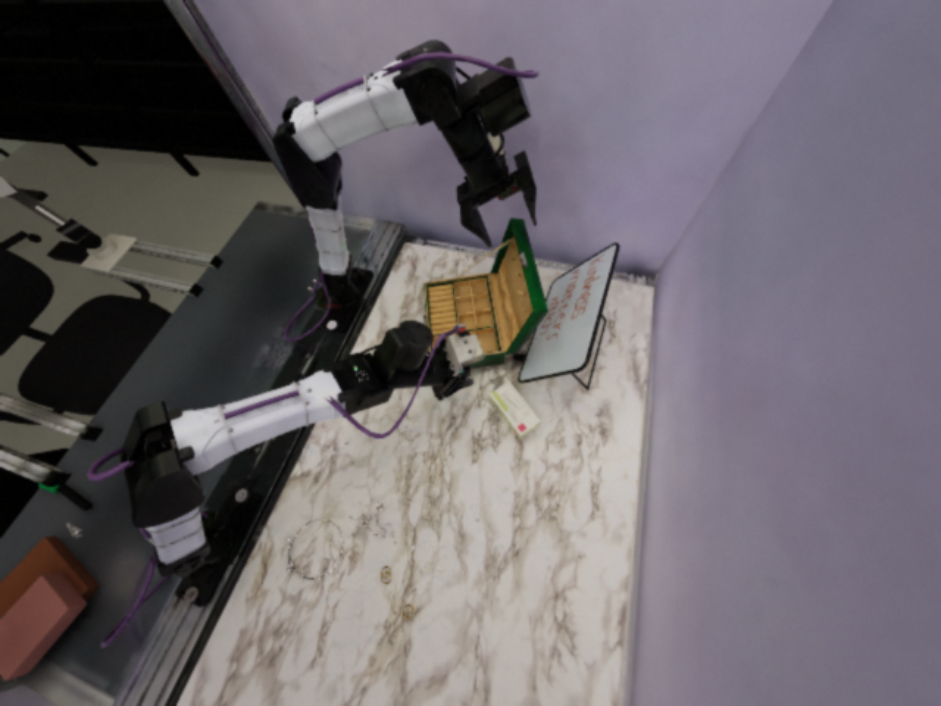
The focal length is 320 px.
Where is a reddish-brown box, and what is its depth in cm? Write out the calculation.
Location: (52, 590)
Edges: (10, 607), (53, 644)
Size in pixels = √((53 − 10)² + (644 − 607)²) = 57 px
Actual size ≈ 10.5 cm
Distance from the camera = focal length × actual size / size in pixels = 320 × 10.5 / 57 = 58.9 cm
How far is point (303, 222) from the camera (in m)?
1.02
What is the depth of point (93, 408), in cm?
113.0
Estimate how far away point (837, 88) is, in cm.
35.3
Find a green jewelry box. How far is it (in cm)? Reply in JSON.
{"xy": [515, 299], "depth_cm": 69.4}
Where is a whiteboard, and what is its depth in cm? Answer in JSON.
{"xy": [560, 346], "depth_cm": 63.1}
